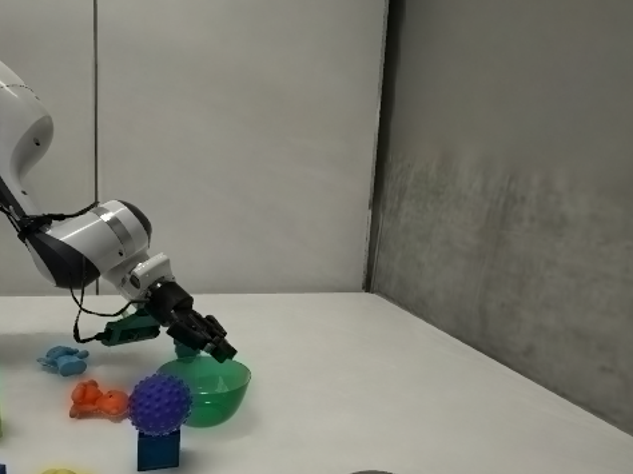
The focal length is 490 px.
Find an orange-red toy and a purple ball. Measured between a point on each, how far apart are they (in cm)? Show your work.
Orange-red toy: pixel (94, 398), depth ~ 79.9 cm
Purple ball: pixel (156, 407), depth ~ 64.7 cm
Offset in the image plane ~ 17.1 cm
Depth offset = 79.9 - 64.7 = 15.2 cm
Total distance = sqrt(offset in the image plane**2 + depth offset**2) = sqrt(17.1**2 + 15.2**2) = 22.9 cm
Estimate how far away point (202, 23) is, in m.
1.33
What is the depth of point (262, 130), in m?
1.49
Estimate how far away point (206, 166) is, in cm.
143.7
